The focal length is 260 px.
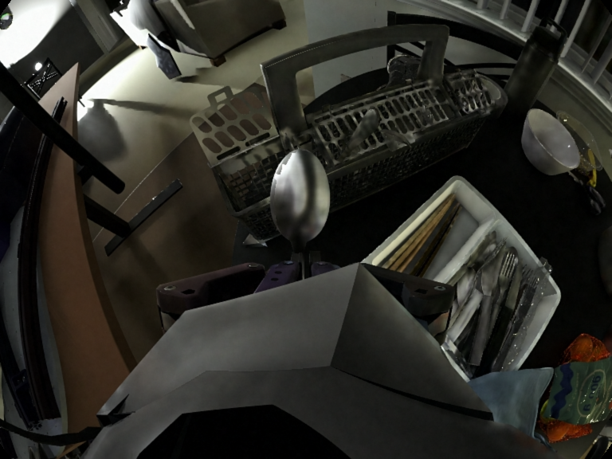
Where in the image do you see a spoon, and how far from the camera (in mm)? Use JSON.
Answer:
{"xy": [293, 196], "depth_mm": 155}

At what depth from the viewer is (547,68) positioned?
29.3 centimetres

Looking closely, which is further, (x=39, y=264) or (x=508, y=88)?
(x=508, y=88)

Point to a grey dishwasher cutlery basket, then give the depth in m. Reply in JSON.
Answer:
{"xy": [285, 135], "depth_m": 0.297}

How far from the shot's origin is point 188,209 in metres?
1.311

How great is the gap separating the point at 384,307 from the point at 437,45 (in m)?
0.379

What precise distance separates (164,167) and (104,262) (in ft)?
2.375

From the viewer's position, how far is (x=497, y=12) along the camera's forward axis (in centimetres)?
45.6

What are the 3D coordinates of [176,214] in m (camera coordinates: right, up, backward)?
(-0.721, 0.082, -1.308)

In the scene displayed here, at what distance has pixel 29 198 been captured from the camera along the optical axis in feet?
0.790

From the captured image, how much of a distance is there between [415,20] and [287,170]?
2.306 ft

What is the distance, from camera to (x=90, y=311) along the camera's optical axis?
0.199m

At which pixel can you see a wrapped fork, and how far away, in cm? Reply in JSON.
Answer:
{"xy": [517, 339], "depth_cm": 26.4}

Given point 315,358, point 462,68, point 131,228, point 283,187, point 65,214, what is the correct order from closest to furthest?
point 315,358, point 283,187, point 65,214, point 462,68, point 131,228

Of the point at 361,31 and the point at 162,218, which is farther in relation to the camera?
the point at 162,218

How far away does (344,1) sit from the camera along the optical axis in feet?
2.398

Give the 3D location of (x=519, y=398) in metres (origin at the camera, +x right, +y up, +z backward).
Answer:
(0.300, -0.237, -0.215)

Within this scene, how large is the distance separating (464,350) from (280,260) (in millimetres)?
307

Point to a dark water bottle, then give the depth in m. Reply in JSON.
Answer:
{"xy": [520, 84], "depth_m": 0.375}

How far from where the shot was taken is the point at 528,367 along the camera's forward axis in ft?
0.888

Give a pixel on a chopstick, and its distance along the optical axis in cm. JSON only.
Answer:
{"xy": [413, 270], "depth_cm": 35.2}

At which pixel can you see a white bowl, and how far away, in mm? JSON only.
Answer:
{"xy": [547, 158], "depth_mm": 336}

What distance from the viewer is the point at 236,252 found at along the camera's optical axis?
0.405 meters
